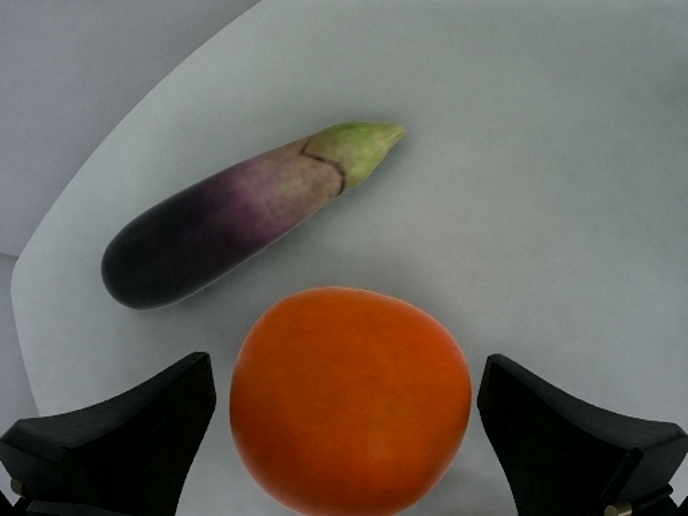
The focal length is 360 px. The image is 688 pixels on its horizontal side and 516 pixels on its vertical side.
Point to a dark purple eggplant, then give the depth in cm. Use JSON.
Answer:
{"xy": [148, 253], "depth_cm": 13.6}

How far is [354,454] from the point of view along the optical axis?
7.0cm

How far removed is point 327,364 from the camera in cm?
7.7

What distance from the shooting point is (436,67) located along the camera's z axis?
15.8 centimetres

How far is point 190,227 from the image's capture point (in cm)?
13.4

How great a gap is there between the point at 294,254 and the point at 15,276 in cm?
31.3

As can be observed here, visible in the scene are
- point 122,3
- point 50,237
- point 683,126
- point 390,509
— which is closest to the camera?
point 390,509

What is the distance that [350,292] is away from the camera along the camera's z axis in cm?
9.8

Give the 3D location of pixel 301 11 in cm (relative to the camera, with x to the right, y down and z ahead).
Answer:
(-2.7, -15.7, 18.8)

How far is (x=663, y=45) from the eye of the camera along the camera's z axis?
0.12 meters

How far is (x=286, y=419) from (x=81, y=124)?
0.27 meters

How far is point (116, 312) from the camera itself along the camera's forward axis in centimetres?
19.2

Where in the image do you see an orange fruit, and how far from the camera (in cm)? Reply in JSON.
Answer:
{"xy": [328, 378], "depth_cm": 7.6}

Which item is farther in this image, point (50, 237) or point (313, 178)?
point (50, 237)

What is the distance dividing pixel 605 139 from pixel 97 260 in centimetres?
30.8

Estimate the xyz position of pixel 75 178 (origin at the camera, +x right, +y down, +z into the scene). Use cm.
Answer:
(-21.9, -6.5, 22.8)

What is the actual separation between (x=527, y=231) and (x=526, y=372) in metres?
0.07

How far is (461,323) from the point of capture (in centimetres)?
13.9

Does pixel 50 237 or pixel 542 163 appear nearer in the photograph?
pixel 542 163
